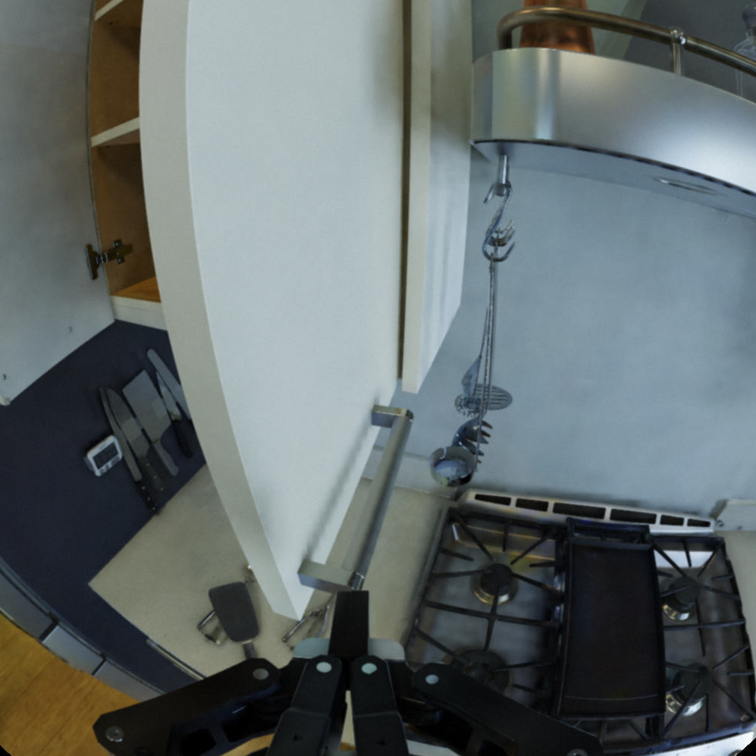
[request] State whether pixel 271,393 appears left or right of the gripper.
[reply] Left
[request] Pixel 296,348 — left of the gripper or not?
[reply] Yep
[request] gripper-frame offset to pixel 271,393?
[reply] Left by 3 cm, up by 9 cm, forward by 2 cm
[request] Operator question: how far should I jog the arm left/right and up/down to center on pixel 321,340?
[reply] Left by 2 cm, up by 11 cm
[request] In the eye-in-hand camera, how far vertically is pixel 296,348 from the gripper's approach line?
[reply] Up by 10 cm
